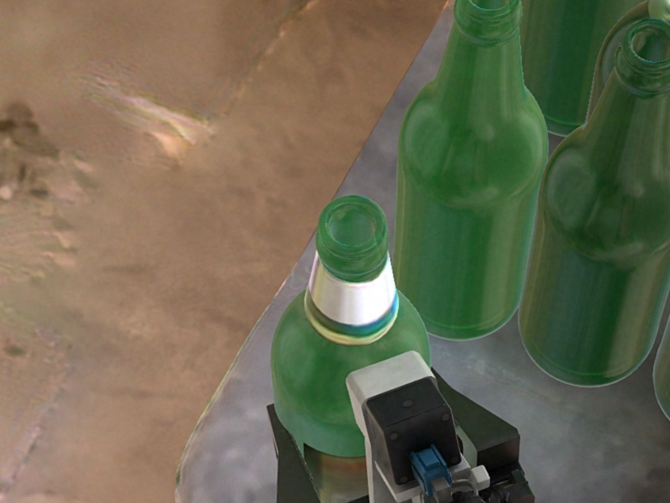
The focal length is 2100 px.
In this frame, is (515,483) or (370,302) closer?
(370,302)

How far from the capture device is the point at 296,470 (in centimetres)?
91.8

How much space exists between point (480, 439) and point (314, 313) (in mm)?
106

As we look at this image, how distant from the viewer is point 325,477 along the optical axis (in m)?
0.958

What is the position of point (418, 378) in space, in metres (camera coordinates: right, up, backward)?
(0.034, -0.051, -0.848)

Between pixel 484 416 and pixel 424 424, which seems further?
pixel 484 416

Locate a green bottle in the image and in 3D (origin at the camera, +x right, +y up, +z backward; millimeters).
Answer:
(596, 274), at (119, -10, -960)

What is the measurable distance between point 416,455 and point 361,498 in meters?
0.075

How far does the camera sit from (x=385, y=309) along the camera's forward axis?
0.852 meters

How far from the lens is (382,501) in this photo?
0.868m

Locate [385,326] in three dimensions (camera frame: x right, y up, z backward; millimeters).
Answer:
(21, -31, -861)

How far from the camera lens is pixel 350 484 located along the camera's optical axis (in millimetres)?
961

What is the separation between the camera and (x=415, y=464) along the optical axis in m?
0.829

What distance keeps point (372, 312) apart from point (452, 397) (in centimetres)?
11.0

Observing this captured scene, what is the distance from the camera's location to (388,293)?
0.845 metres

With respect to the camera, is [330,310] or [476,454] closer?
[330,310]

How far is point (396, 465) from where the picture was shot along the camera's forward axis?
833 mm

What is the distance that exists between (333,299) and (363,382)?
40 millimetres
